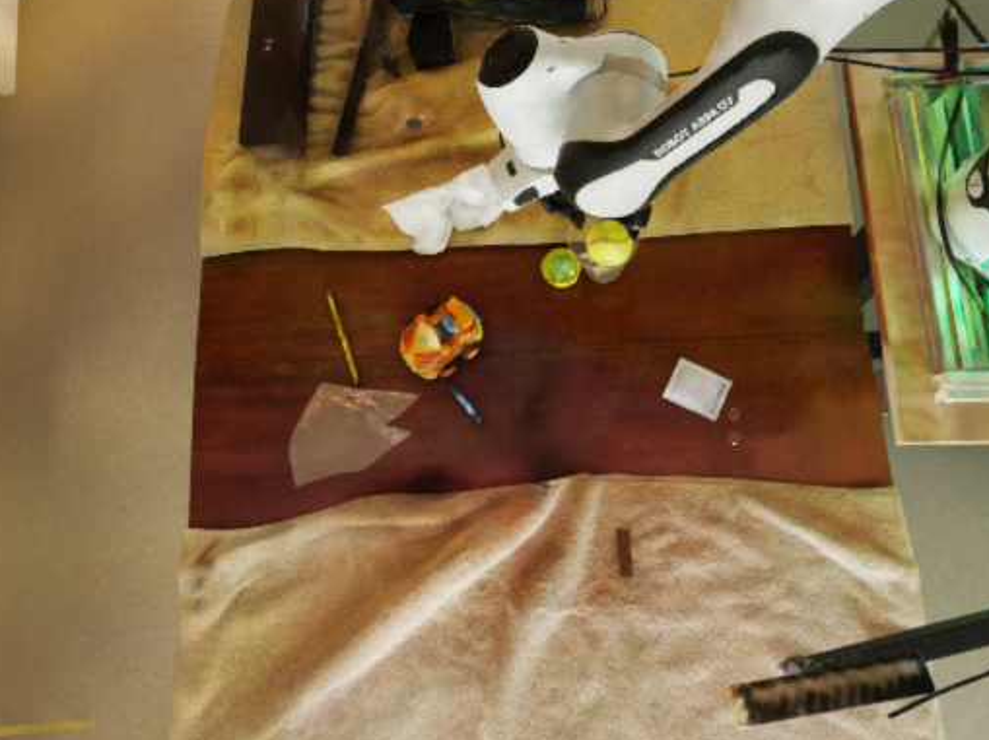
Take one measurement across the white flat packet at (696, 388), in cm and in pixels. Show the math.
True size ~ 8.1 cm
Edge pixels: (671, 376), (724, 401)
Size in the image = sqrt((724 - 671)**2 + (401 - 376)**2) = 59 px
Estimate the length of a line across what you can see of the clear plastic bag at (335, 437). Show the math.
True size ~ 14.6 cm
Edge pixels: (293, 432), (394, 445)
Size in the image = sqrt((394 - 293)**2 + (445 - 432)**2) = 102 px
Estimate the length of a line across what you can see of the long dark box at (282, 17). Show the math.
True size ~ 10.7 cm
Edge pixels: (250, 15), (314, 19)
Size in the image = sqrt((314 - 250)**2 + (19 - 15)**2) = 64 px
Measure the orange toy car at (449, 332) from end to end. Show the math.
True size ~ 12.5 cm
Edge pixels: (408, 364), (476, 312)
Size in the image = sqrt((476 - 408)**2 + (364 - 312)**2) = 86 px
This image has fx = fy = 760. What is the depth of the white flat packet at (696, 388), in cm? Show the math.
Depth = focal length * true size / size in the image = 760 * 8.1 / 59 = 104.3 cm
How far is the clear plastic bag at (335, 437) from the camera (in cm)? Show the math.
Depth = focal length * true size / size in the image = 760 * 14.6 / 102 = 108.8 cm
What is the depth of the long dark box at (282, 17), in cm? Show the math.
Depth = focal length * true size / size in the image = 760 * 10.7 / 64 = 127.1 cm
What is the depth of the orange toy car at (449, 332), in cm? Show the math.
Depth = focal length * true size / size in the image = 760 * 12.5 / 86 = 110.5 cm
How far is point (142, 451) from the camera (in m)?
1.953
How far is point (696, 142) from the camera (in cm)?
62.4
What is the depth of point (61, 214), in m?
2.176
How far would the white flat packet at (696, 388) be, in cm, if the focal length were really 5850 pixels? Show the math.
Depth = focal length * true size / size in the image = 5850 * 8.1 / 59 = 803.1 cm
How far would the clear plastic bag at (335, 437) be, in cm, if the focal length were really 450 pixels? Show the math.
Depth = focal length * true size / size in the image = 450 * 14.6 / 102 = 64.4 cm
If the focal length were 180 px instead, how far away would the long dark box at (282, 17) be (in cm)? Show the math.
Depth = focal length * true size / size in the image = 180 * 10.7 / 64 = 30.1 cm
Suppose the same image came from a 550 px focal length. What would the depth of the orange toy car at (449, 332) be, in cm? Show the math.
Depth = focal length * true size / size in the image = 550 * 12.5 / 86 = 79.9 cm
